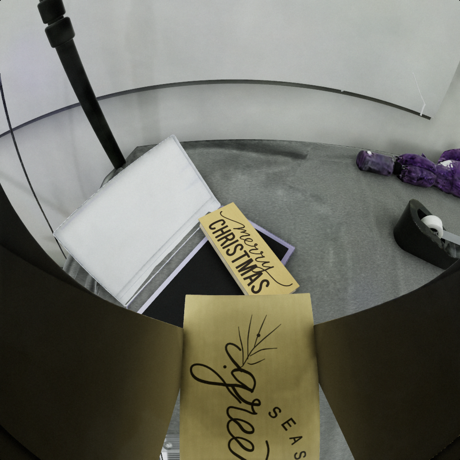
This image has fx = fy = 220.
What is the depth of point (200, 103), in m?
0.343
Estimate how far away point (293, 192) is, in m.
0.340
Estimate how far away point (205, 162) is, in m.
0.374
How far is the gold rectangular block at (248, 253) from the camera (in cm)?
25.8
